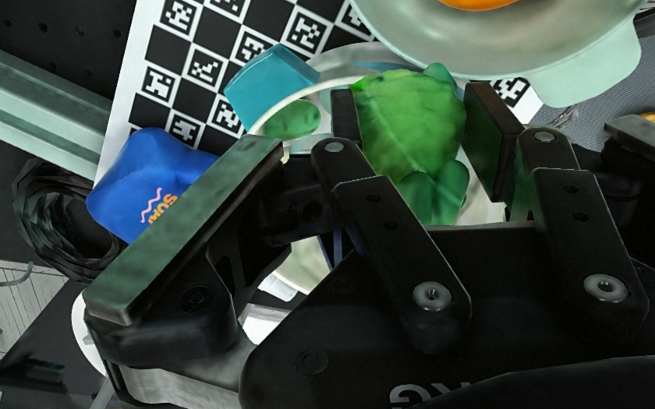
how much farther pixel (36, 139) is than pixel (446, 383):
0.248 meters.
farther from camera (pixel (602, 200) vs pixel (408, 137)):
Pixel (408, 137).
closest to lens, pixel (622, 71) or pixel (249, 239):
Pixel (249, 239).
Distance (pixel (249, 239), pixel (408, 137)):
0.059 meters.
